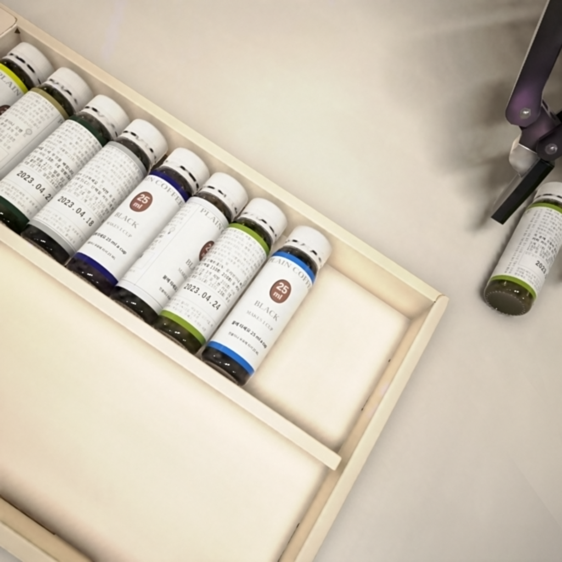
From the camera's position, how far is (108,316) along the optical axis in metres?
0.241

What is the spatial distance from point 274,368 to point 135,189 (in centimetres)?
10.5

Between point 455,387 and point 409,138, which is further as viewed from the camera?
point 409,138

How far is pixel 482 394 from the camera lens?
0.259 meters

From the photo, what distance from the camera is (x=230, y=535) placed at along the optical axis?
21.6 centimetres

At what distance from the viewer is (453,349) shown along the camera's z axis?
265mm

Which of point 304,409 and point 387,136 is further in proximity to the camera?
point 387,136

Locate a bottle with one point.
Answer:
(526, 257)

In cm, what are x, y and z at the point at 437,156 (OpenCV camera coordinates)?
(9.2, -7.3, 30.9)

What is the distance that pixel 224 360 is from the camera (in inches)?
8.59

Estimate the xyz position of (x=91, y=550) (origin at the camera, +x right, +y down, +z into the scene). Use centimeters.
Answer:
(-7.4, 10.6, 20.7)

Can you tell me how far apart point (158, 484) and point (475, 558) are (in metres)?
0.141

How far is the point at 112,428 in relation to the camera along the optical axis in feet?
0.736

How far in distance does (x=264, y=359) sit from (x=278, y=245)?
2.34 inches

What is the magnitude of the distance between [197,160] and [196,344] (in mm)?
90

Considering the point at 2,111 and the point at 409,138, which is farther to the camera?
the point at 409,138

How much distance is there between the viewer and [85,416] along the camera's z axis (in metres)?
0.224

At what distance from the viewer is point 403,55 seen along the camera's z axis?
334 mm
